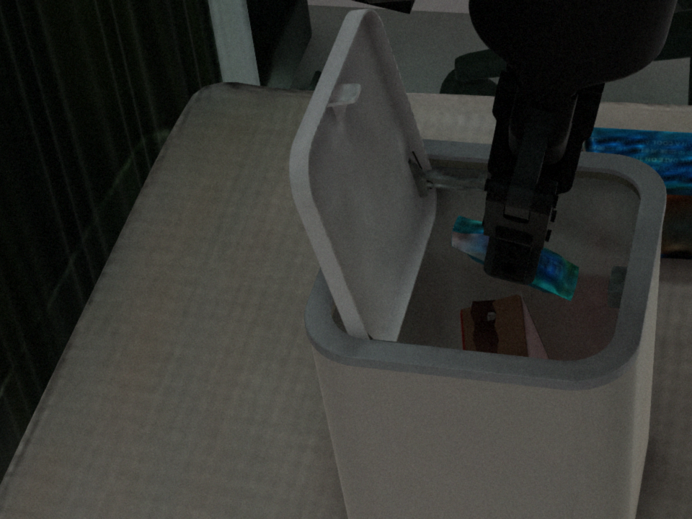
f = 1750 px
Report the point-to-point distance between point 420,431 and point 632,366.
(1) 9.5 centimetres
(2) 5.9 centimetres
(3) 3.7 centimetres
(1)
Which one is more distant from the lens: point 526,151 or point 414,504?
(1) point 414,504
(2) point 526,151
(1)
distance from point 641,58 to point 479,442?
(1) 11.8 centimetres
(2) 18.8 centimetres
(3) 7.4 centimetres
(4) 29.9 centimetres
(2)
